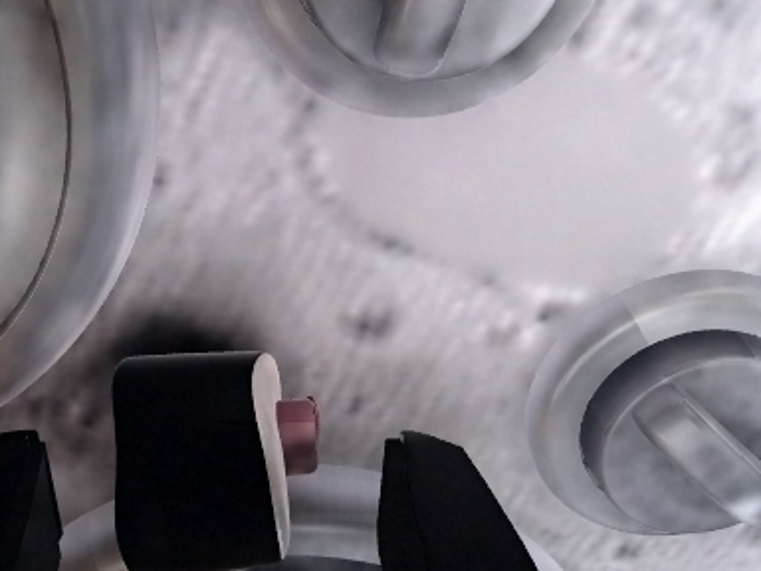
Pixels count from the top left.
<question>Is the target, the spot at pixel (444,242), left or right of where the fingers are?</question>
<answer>Right.</answer>
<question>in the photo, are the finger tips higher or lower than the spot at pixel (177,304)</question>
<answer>Lower.</answer>
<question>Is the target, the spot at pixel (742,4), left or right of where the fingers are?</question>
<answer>Right.</answer>
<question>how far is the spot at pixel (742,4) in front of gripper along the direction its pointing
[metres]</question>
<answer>Approx. 0.029 m.</answer>
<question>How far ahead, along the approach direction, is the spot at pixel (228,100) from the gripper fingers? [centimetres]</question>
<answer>Approx. 2.7 cm.</answer>
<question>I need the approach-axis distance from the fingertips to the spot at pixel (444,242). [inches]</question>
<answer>Approx. 0.9 in.</answer>
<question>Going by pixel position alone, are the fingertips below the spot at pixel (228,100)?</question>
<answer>Yes.</answer>
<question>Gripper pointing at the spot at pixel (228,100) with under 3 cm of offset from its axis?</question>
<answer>No.</answer>
